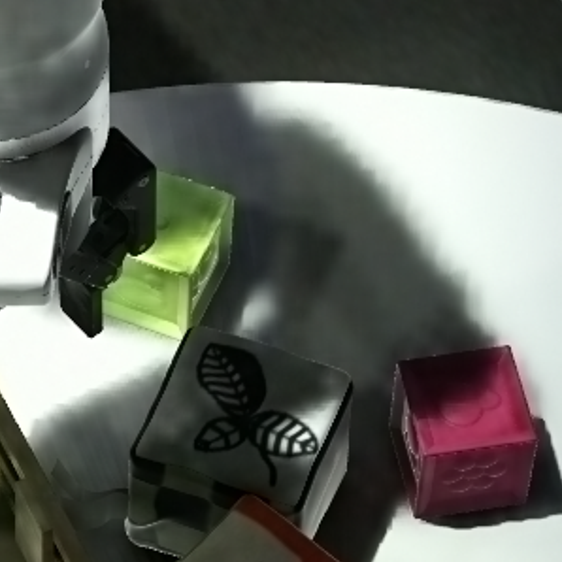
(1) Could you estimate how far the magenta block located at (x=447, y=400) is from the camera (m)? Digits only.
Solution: 1.57
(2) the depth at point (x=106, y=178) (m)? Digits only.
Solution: 1.40
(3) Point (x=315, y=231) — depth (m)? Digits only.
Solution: 1.69
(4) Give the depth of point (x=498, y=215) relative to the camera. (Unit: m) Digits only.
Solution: 1.70
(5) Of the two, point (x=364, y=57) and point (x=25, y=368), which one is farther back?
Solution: point (x=364, y=57)
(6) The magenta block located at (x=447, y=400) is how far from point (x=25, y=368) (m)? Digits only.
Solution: 0.21
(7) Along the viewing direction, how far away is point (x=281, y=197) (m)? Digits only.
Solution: 1.70
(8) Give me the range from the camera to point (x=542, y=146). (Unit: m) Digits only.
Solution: 1.73
